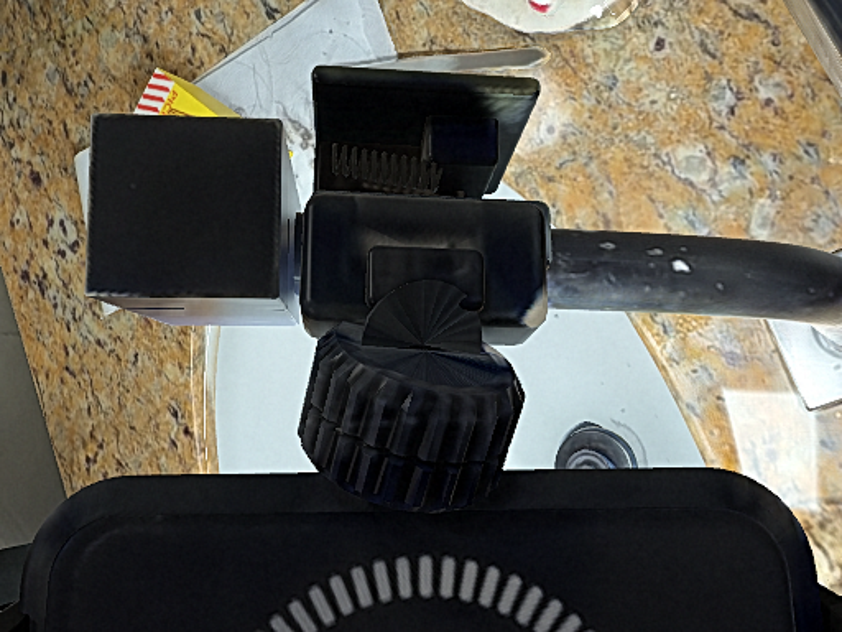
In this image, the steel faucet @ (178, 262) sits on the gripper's left.
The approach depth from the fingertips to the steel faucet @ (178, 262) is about 1in.
